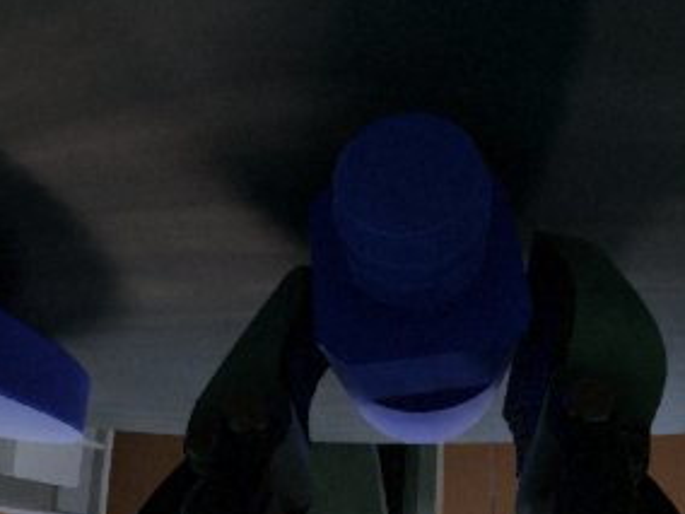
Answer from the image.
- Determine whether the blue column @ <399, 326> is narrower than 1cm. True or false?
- False.
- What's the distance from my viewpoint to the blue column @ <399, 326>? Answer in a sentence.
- Looking through the camera, the blue column @ <399, 326> is about 85mm away.
